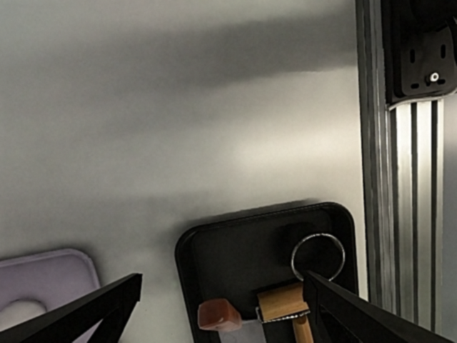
gripper advance to level with the round container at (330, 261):
0.109 m
the wooden double ended rolling pin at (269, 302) vertical offset from gripper line, tool frame:
down 0.122 m
up/down move to align with the surface at (271, 38) (tool frame):
up 0.232 m
end effector to the wooden double ended rolling pin axial:
0.107 m
